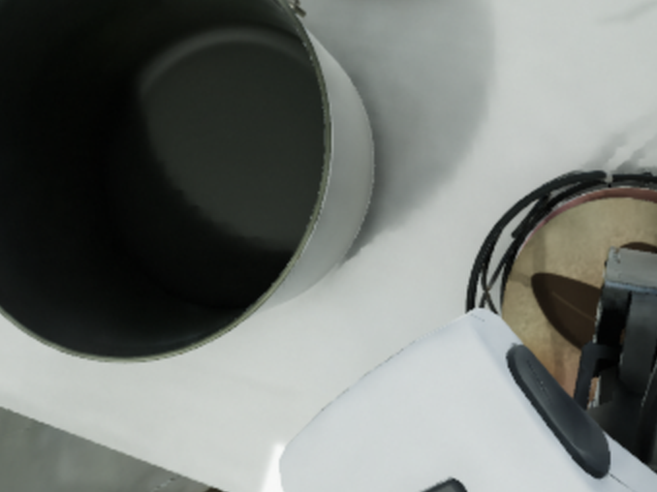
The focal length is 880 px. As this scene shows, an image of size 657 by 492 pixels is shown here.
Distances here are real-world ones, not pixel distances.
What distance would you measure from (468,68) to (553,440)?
0.27 meters

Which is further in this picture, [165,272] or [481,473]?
[165,272]

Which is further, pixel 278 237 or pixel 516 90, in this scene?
pixel 278 237

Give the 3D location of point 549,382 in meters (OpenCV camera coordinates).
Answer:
(0.050, 0.031, 0.197)

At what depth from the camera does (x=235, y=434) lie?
45.4cm

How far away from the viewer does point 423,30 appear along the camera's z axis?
1.383 ft

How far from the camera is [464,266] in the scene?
0.42 meters

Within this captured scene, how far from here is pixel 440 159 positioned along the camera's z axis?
420mm

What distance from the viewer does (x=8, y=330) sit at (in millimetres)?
493

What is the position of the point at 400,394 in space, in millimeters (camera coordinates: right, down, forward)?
(16, 32, 193)

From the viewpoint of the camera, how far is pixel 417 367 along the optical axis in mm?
192

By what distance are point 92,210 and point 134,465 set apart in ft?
1.70

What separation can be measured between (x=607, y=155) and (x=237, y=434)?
22.9 centimetres

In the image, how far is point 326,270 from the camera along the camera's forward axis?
1.372ft

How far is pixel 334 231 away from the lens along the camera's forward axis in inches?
14.73

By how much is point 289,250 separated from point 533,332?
129 millimetres
